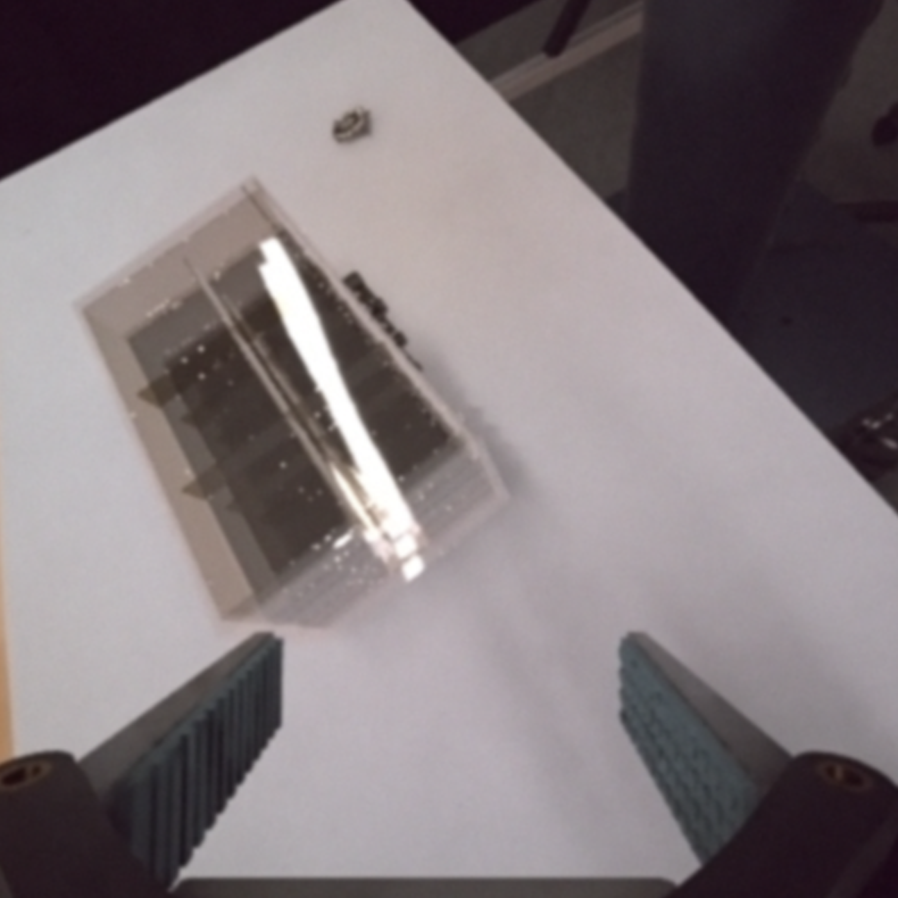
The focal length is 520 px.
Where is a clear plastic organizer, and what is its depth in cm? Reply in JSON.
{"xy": [267, 458], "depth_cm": 23.3}
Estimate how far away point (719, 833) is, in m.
0.081
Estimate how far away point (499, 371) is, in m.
0.345
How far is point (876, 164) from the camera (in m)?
1.083
